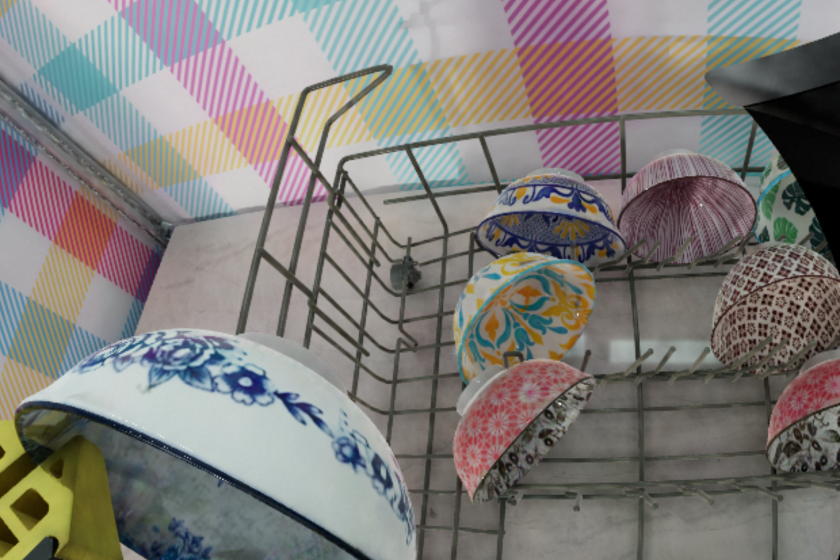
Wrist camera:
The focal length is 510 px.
1. Distance from the wire dish rack located at column 404, row 274 to the patterned bowl located at column 534, row 393? (Unit: meters)
0.230 m
2. What's the patterned bowl located at column 534, row 393's width? (Unit: meters)
0.097 m
